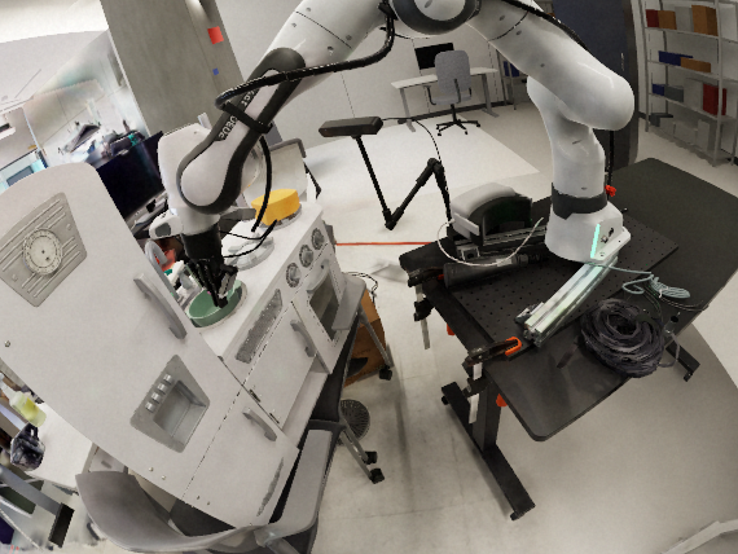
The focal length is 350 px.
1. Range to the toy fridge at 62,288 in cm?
about 30.8 cm
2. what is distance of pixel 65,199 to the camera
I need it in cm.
about 30.6 cm
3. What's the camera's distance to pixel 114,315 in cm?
about 38.1 cm
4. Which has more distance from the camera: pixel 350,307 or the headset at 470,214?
pixel 350,307
